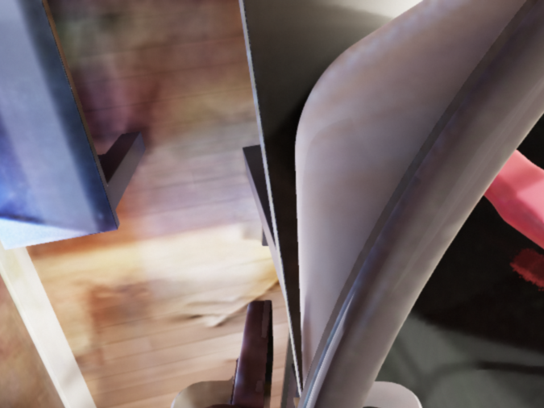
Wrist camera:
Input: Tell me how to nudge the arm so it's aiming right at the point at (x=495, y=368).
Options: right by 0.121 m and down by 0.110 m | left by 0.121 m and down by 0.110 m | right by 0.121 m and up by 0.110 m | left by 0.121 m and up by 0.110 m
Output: right by 0.121 m and down by 0.110 m
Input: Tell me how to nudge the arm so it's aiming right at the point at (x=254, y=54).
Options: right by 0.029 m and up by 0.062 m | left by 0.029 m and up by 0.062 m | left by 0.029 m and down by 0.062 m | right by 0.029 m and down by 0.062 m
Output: left by 0.029 m and up by 0.062 m
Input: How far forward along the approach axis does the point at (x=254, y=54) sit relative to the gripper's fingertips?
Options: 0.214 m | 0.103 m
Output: 0.214 m
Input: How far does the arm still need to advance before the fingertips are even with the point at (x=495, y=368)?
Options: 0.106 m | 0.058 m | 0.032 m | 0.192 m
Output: 0.106 m
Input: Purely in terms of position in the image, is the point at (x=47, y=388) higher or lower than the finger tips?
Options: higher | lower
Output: lower
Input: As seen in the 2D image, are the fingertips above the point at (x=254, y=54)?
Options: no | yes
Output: no
